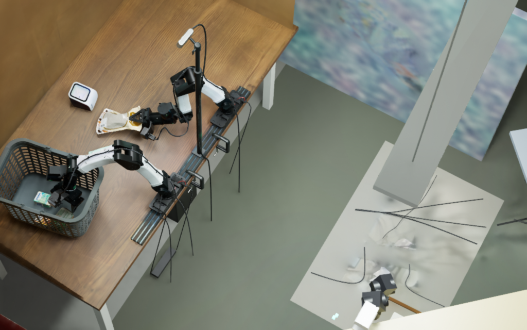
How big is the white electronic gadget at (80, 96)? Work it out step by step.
Real span ≈ 13.4 cm
Edge pixels: (69, 91), (95, 102)
Span in pixels = √((95 - 69)² + (102 - 91)²) = 28 px
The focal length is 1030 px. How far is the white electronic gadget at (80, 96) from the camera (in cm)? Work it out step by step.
Depth = focal length · real span / span in pixels = 1030 · 13.4 / 28 = 492.9 cm
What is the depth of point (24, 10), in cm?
422.4
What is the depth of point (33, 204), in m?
4.473
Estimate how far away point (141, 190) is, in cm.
455.2
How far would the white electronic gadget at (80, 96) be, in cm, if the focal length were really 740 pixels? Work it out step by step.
Depth = focal length · real span / span in pixels = 740 · 13.4 / 28 = 354.1 cm
